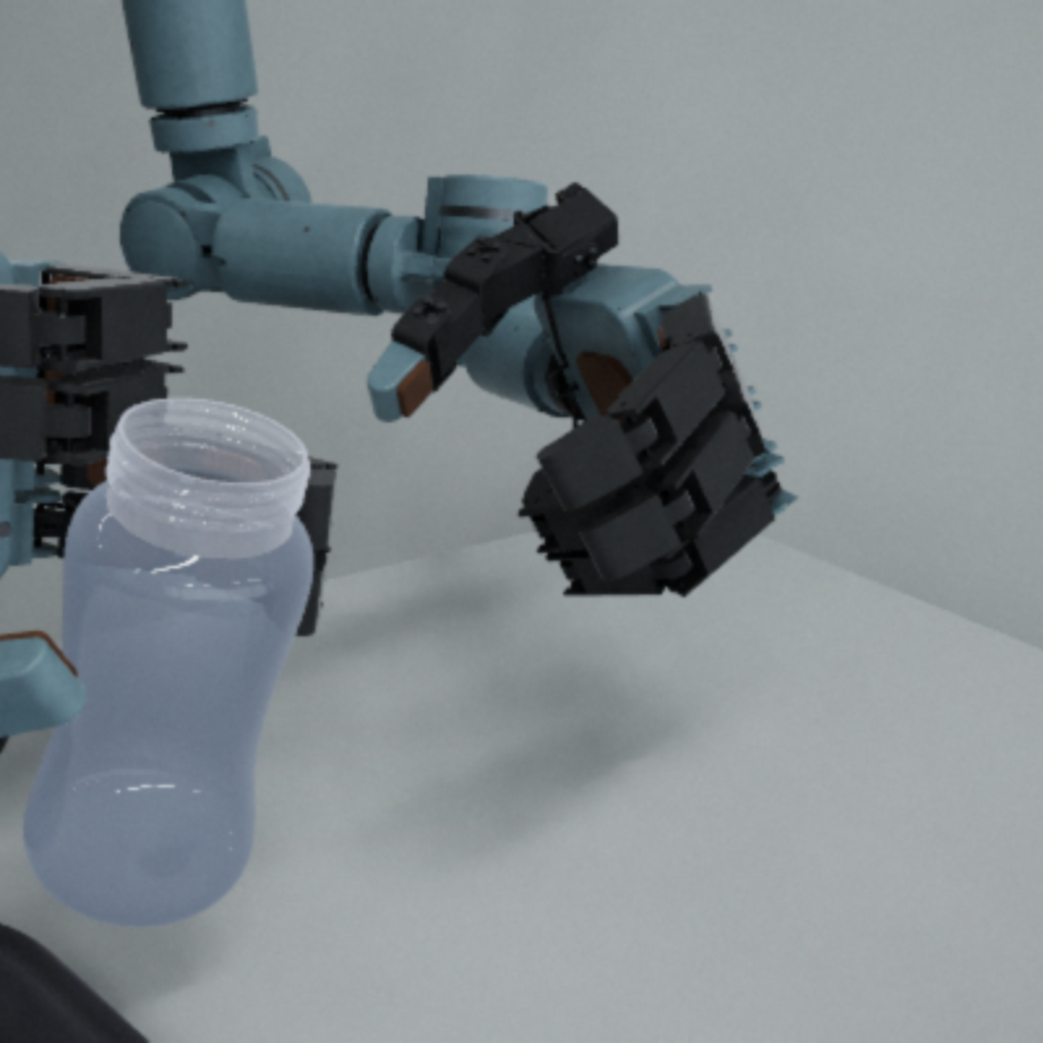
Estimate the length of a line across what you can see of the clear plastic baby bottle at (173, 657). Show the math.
Physical size ≈ 14.9 cm
Endpoints: (133, 927), (213, 401)
Size in pixels = √((213 - 133)² + (927 - 401)²) = 532 px
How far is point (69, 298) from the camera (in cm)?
29.5
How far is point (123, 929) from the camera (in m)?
0.390
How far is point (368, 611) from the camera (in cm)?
65.1
